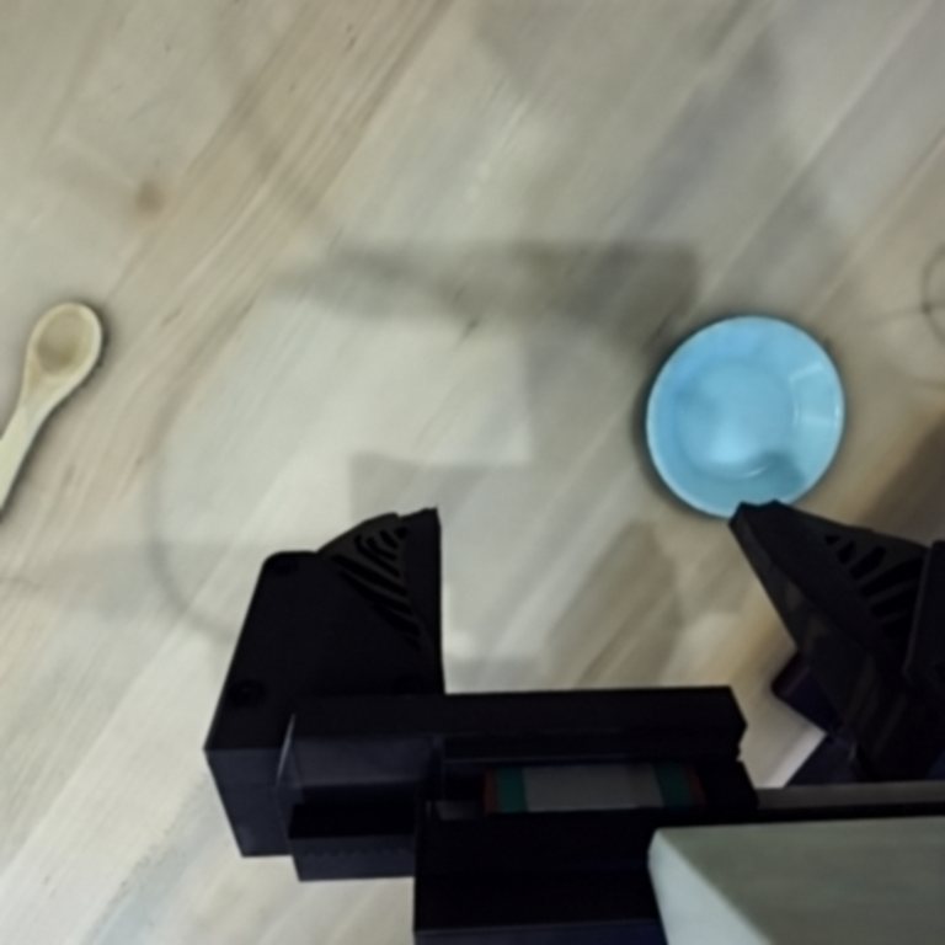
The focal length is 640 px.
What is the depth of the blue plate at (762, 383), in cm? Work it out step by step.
Actual size: about 7.9 cm
Opposite edges: (647, 436), (841, 393)
Size in the image = sqrt((841 - 647)^2 + (436 - 393)^2) = 199 px
Distance from the camera = focal length * actual size / size in the image = 640 * 7.9 / 199 = 25.4 cm
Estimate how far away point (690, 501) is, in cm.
25.9
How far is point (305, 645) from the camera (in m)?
0.13
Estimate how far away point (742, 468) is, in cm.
26.6
